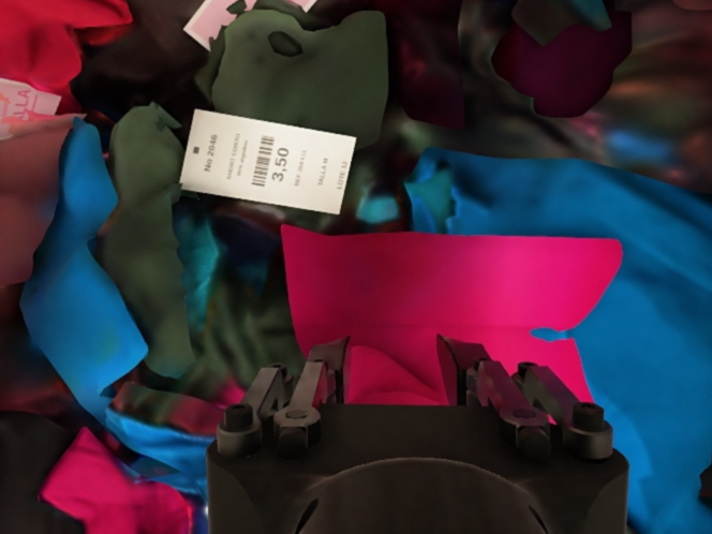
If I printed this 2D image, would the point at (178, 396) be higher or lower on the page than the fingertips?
lower
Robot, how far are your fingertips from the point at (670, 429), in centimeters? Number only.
13.6
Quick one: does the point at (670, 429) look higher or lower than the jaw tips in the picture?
lower
